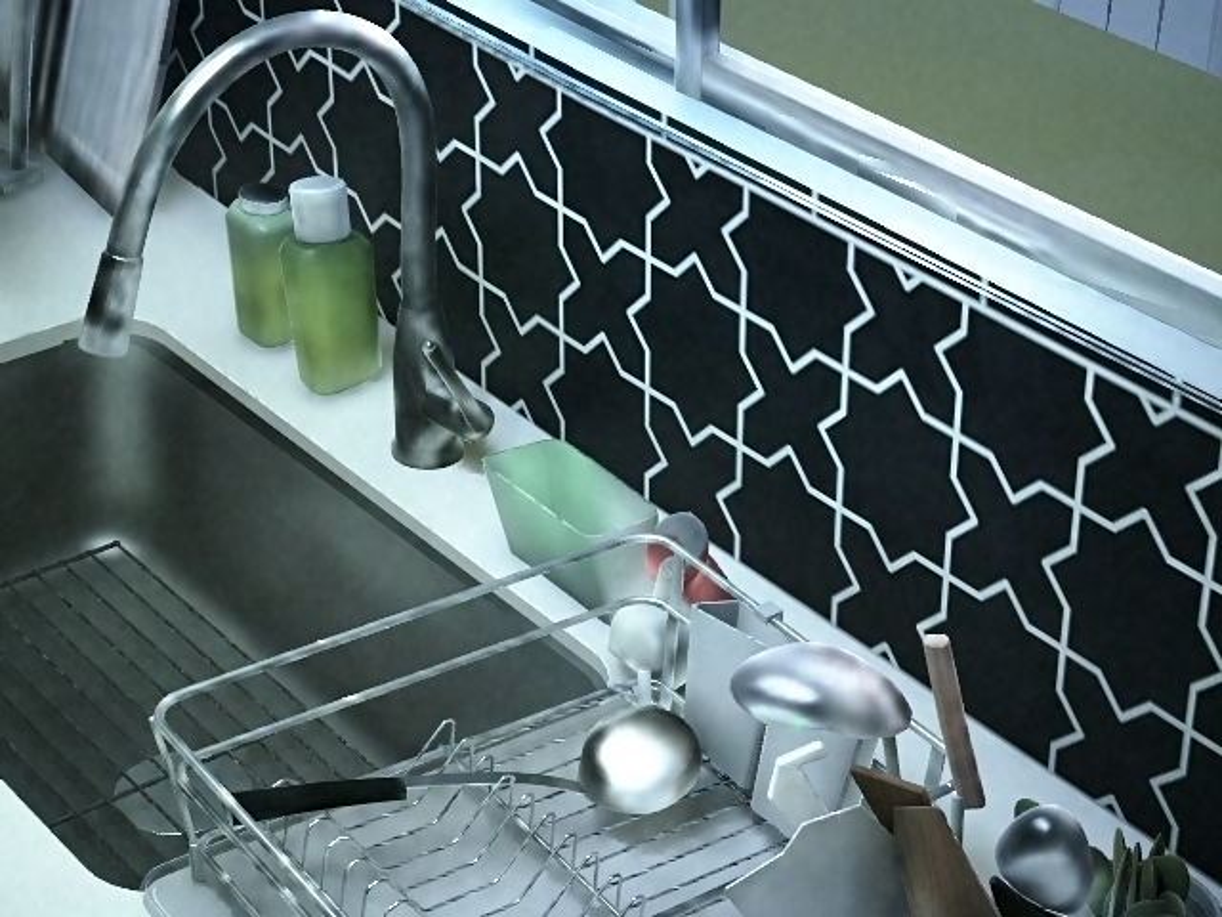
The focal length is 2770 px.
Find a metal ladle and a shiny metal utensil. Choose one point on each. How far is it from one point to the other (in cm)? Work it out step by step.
Metal ladle: pixel (821, 686), depth ≈ 137.2 cm
Shiny metal utensil: pixel (1051, 849), depth ≈ 131.5 cm
Difference across the image ≈ 12.7 cm
Depth difference = 137.2 - 131.5 = 5.7 cm
Straight-line distance = sqrt(difference across the image^2 + depth difference^2) = sqrt(12.7^2 + 5.7^2) = 13.9 cm
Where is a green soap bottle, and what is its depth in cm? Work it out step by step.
Location: (350, 316)
Edge pixels: (325, 244), (336, 393)
Span in the image = sqrt((336 - 325)^2 + (393 - 244)^2) = 149 px
Physical span ≈ 12.7 cm
Depth = focal length * physical span / span in the image = 2770 * 12.7 / 149 = 236.1 cm
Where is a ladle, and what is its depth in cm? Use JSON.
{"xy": [652, 772], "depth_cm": 172.8}
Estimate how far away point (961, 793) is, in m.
1.40
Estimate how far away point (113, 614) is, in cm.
239.4
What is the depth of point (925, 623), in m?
1.88
